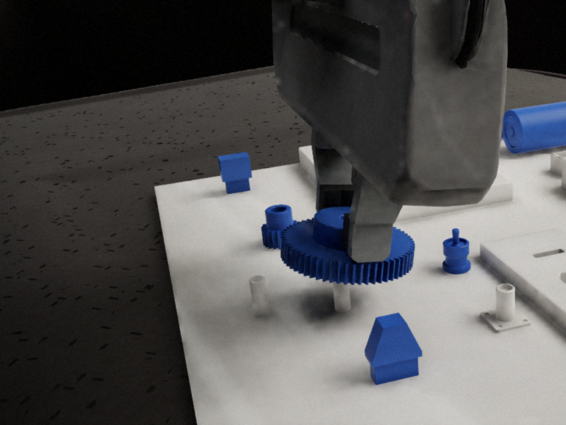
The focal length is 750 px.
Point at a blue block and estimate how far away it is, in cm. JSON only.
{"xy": [396, 352], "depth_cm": 29.3}
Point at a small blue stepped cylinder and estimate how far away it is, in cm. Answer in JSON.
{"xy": [455, 257], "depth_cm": 38.0}
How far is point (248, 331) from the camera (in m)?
0.346
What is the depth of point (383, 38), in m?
0.245
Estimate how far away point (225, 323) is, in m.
0.354
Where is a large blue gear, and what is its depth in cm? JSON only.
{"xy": [301, 253], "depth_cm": 32.7}
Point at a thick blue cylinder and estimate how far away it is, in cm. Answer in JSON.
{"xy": [531, 121], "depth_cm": 54.6}
